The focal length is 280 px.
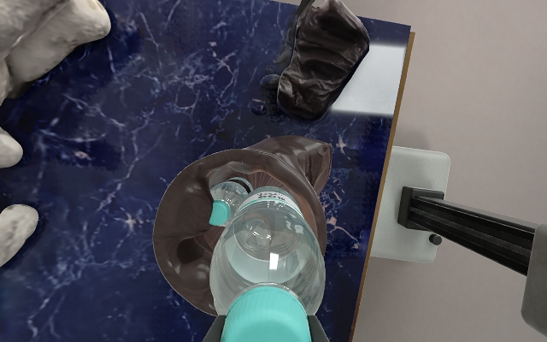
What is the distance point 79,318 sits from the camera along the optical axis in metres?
0.59

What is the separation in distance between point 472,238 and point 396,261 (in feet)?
2.22

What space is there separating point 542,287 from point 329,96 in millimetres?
442

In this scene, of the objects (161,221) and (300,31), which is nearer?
(161,221)

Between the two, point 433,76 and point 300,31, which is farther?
point 433,76

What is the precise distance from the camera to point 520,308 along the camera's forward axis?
1.37 meters

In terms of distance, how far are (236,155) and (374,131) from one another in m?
0.35

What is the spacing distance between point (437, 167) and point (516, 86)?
0.63m

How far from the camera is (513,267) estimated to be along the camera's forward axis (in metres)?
0.60

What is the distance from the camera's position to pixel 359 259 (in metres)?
0.58

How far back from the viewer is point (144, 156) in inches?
22.66

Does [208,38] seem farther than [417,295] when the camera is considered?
No

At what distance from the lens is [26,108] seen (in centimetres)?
57.2

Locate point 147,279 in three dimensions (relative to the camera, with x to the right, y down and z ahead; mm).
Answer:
(-263, 225, 588)

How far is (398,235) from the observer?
1162 millimetres

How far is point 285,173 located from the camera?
32.7 cm

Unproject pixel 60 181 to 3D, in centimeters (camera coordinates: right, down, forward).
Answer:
(-43.8, 2.2, 57.9)
